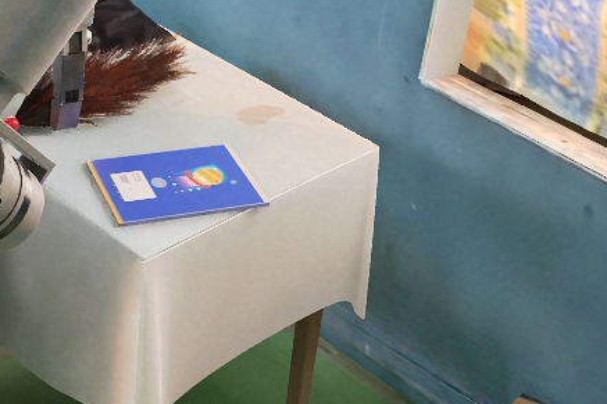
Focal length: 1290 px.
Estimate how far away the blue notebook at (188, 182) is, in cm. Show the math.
Physical size ~ 22.6 cm
Opposite edges: (101, 194), (249, 174)
Size in the image = sqrt((249 - 101)**2 + (194 - 174)**2) = 149 px
Depth = focal length * physical size / size in the image = 1290 * 22.6 / 149 = 195.7 cm
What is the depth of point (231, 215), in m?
1.82
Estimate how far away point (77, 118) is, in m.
1.83
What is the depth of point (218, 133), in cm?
200.6
